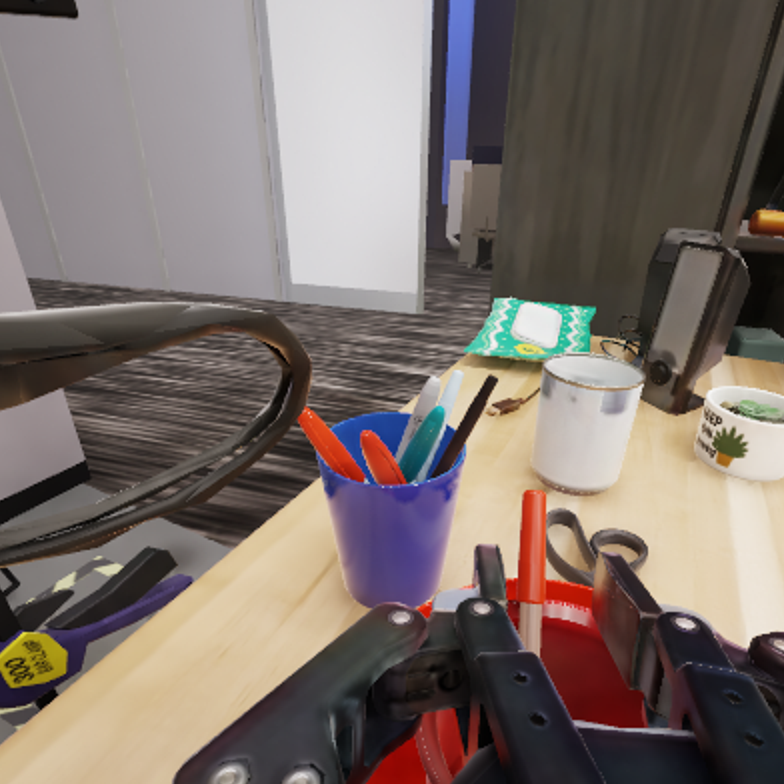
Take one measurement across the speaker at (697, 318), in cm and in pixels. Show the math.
Physical size: about 17.0 cm
Edges: (667, 413), (720, 246)
Size in the image = sqrt((720 - 667)^2 + (413 - 246)^2) = 175 px
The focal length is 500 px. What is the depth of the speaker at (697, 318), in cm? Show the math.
Distance = focal length * physical size / size in the image = 500 * 17.0 / 175 = 48.6 cm
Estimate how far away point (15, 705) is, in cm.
36.8
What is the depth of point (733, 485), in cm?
42.1
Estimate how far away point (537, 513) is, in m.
0.19
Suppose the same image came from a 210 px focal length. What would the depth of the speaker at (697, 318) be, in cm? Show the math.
Distance = focal length * physical size / size in the image = 210 * 17.0 / 175 = 20.4 cm
